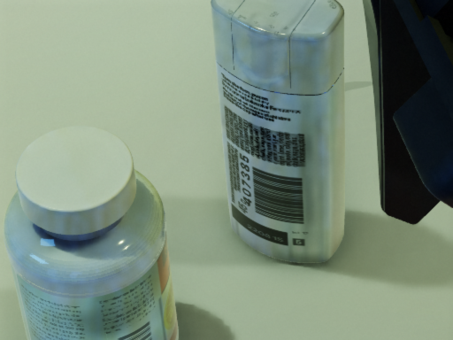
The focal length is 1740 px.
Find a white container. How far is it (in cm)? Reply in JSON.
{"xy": [273, 159], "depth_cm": 62.9}
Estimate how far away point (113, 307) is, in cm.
59.1
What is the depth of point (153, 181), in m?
0.704
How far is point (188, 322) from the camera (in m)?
0.653
